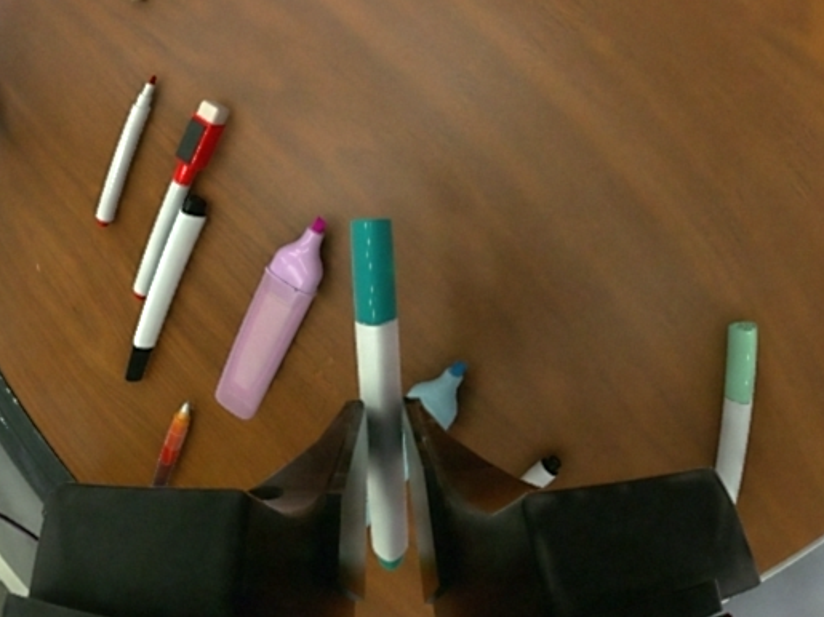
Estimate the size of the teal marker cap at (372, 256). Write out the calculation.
Real span ≈ 3.0 cm
Endpoints: (370, 219), (376, 324)
Span in the image = √((376 − 370)² + (324 − 219)²) = 105 px
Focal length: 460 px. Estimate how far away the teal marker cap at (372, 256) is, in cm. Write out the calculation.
Depth = focal length × real span ÷ span in the image = 460 × 3.0 ÷ 105 = 13.1 cm
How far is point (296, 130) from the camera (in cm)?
17.2
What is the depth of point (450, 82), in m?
0.148
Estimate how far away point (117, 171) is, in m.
0.196
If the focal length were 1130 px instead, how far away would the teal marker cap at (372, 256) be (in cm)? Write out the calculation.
Depth = focal length × real span ÷ span in the image = 1130 × 3.0 ÷ 105 = 32.3 cm
